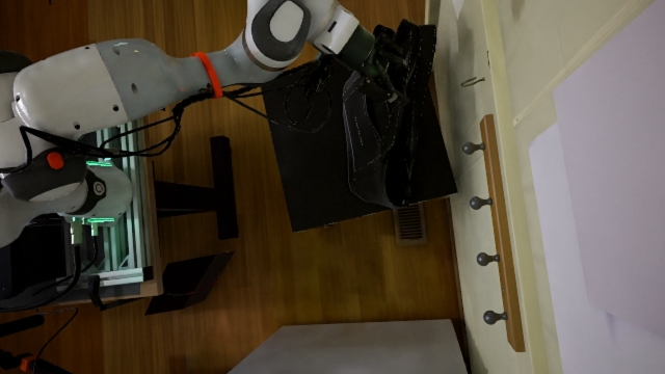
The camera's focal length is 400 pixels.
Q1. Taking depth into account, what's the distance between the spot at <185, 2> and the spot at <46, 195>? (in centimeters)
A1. 175.5 cm

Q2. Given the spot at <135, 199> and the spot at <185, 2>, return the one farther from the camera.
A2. The spot at <185, 2>

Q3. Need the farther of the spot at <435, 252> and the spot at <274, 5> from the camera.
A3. The spot at <435, 252>

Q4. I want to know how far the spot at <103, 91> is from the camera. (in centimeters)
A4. 51.1 cm

